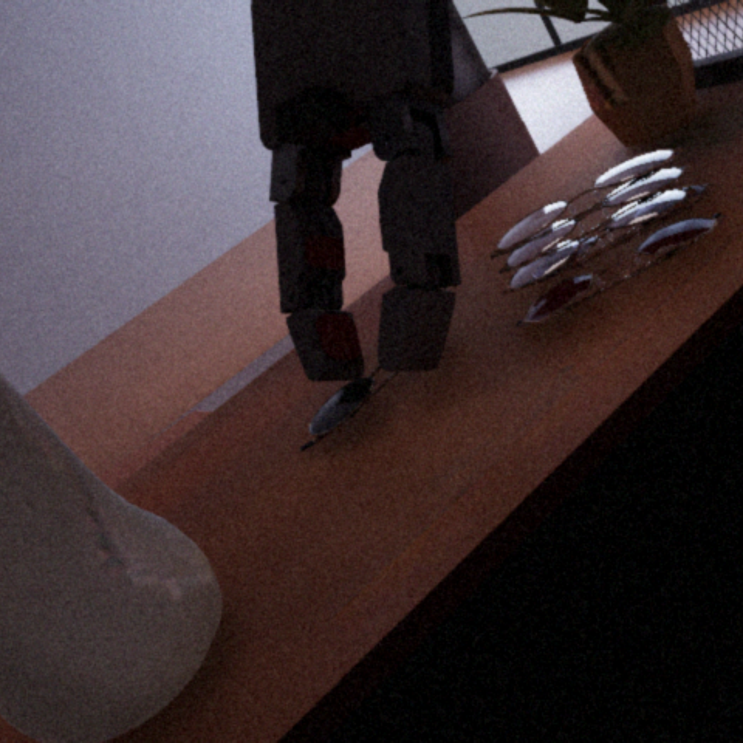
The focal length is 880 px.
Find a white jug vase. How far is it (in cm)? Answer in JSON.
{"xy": [138, 621], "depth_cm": 36.5}
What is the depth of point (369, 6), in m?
0.511
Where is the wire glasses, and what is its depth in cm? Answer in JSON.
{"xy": [547, 270], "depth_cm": 51.3}
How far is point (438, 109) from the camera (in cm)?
52.4
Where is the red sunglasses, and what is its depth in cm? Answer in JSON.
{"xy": [674, 232], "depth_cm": 49.5}
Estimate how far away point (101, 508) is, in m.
0.377
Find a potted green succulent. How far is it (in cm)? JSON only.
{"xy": [655, 71], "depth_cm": 66.6}
